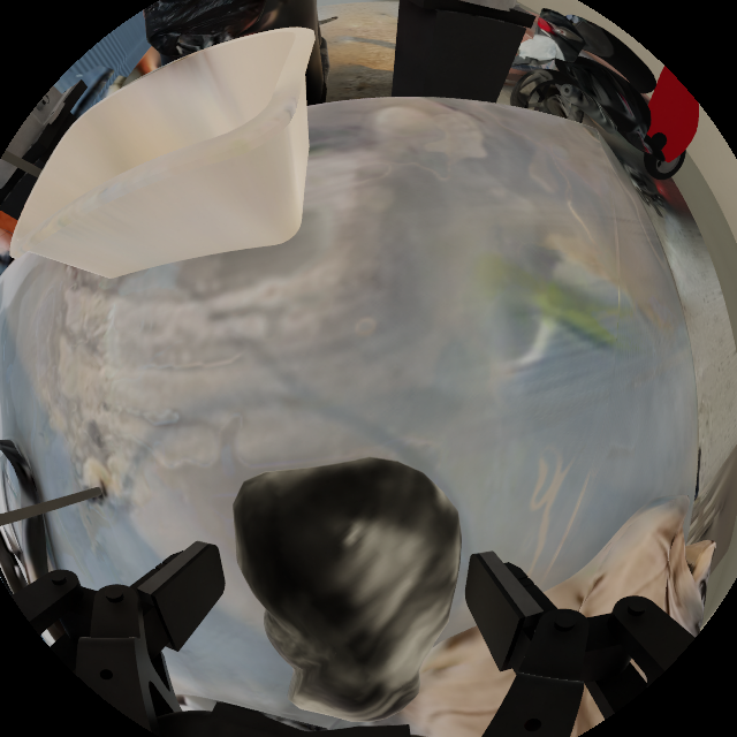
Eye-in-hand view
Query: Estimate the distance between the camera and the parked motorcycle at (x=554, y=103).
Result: Depth: 0.803 metres.
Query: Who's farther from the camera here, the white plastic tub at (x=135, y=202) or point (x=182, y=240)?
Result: Point (x=182, y=240), I'd say.
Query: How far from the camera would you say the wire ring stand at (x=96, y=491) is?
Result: It's roughly 0.092 metres from the lens.
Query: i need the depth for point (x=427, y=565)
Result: I'd estimate 0.076 metres.
